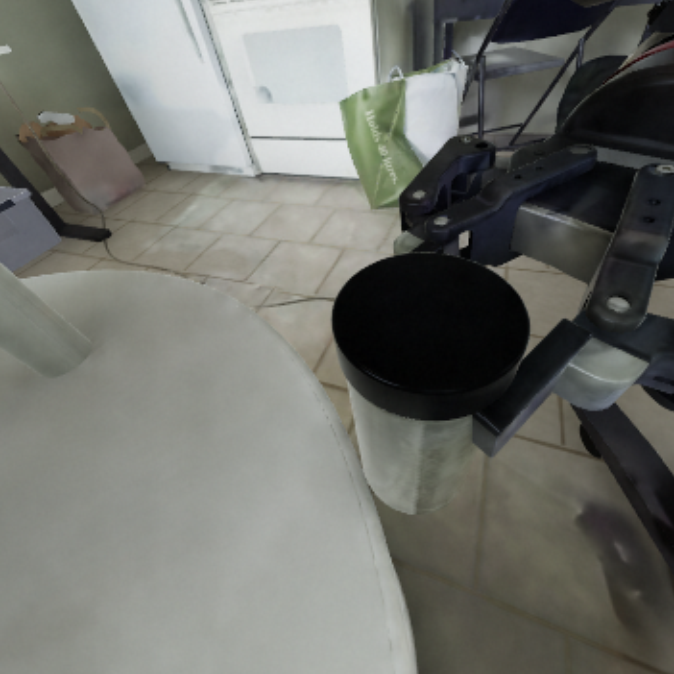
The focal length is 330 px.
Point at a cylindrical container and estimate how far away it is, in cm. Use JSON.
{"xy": [446, 456], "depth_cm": 8.4}
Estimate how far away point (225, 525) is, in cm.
13.7
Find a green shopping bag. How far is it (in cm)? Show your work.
Location: (383, 141)
Opposite edges: (348, 149), (458, 119)
Apparent span = √((458 − 348)² + (149 − 119)²) = 114 px
Actual span ≈ 47.7 cm
Depth = focal length × actual span / apparent span = 330 × 47.7 / 114 = 138.1 cm
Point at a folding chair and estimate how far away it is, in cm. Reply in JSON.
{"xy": [534, 22], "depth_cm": 111.1}
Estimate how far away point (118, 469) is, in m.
0.158
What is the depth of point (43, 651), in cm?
11.5
